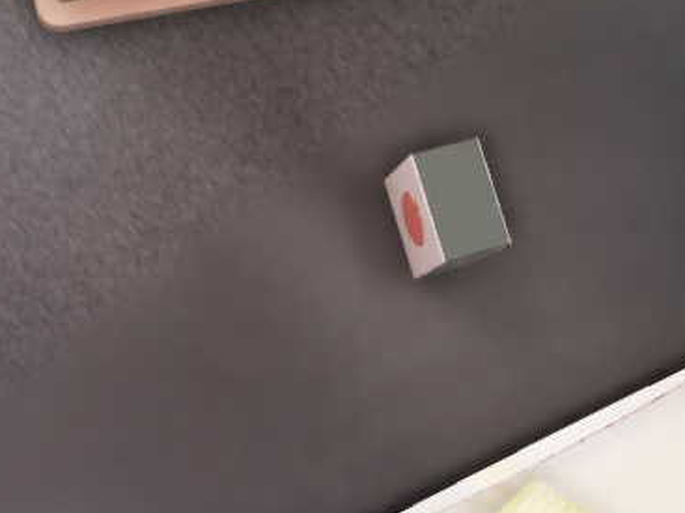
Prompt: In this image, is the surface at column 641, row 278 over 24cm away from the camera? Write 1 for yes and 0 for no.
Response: 1

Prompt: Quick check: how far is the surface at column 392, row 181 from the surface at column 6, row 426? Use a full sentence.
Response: The Euclidean distance from the surface at column 392, row 181 to the surface at column 6, row 426 measures 14.7cm.

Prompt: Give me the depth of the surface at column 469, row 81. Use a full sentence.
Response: The distance between the lens and the surface at column 469, row 81 is 47.3cm.

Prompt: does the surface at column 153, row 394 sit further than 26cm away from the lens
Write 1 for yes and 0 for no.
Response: 1

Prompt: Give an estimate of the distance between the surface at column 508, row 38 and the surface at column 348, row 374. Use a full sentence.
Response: The distance of the surface at column 508, row 38 from the surface at column 348, row 374 is about 13.0cm.

